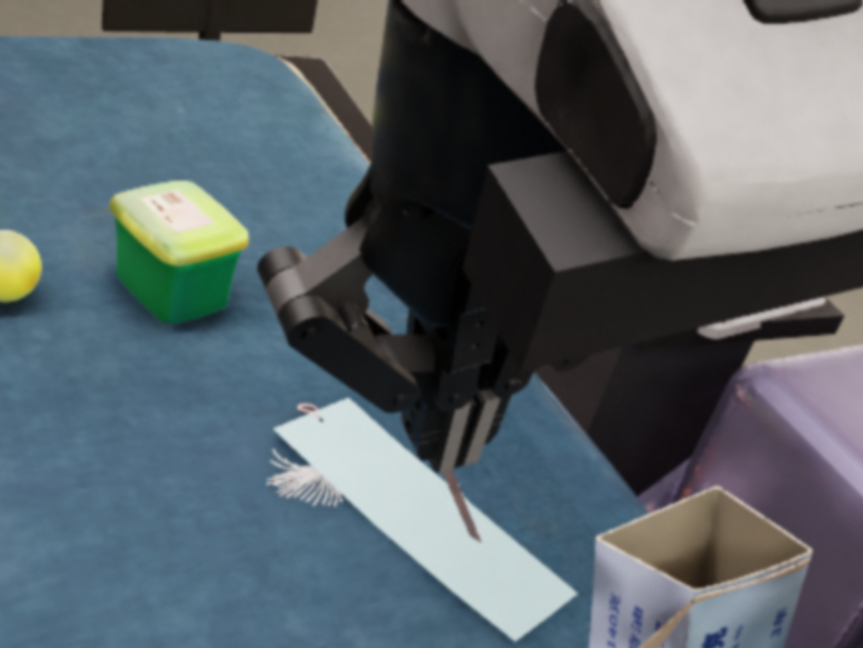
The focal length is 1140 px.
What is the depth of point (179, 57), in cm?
118.0
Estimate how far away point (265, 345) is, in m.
0.830
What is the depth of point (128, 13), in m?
1.777
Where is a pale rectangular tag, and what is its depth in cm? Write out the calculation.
Location: (349, 451)
Endpoints: (287, 423), (530, 631)
Apparent size = sqrt((530 - 287)**2 + (631 - 423)**2) = 320 px
True size ~ 20.8 cm
Distance from the camera = focal length * true size / apparent size = 1140 * 20.8 / 320 = 74.1 cm
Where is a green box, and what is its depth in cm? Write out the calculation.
Location: (155, 230)
Endpoints: (174, 180), (189, 320)
Apparent size = sqrt((189 - 174)**2 + (320 - 180)**2) = 141 px
True size ~ 10.6 cm
Distance from the camera = focal length * true size / apparent size = 1140 * 10.6 / 141 = 85.7 cm
